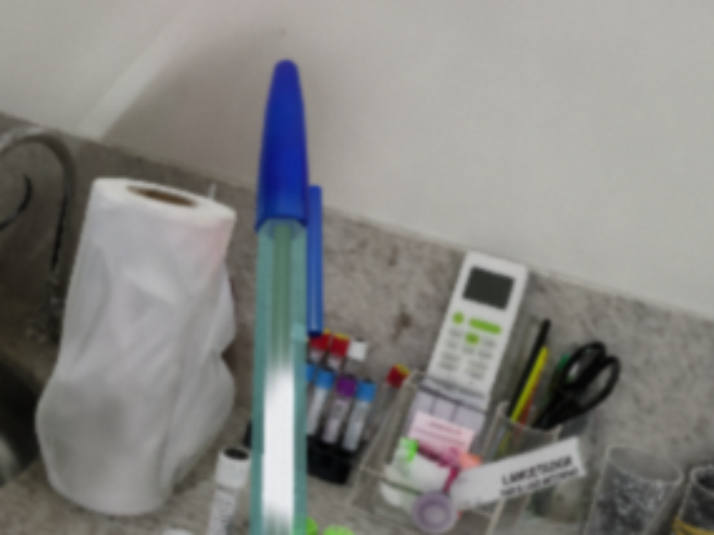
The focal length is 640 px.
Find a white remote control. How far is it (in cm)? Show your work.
Location: (458, 340)
Edge pixels: (455, 394), (499, 259)
Apparent size = sqrt((499 - 455)^2 + (394 - 259)^2) = 142 px
Actual size ≈ 11.3 cm
Distance = focal length * actual size / apparent size = 640 * 11.3 / 142 = 50.9 cm
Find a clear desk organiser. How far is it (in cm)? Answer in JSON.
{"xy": [446, 523], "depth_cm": 40.2}
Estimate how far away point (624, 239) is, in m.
0.473
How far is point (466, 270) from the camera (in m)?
0.491
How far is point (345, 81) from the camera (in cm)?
57.0
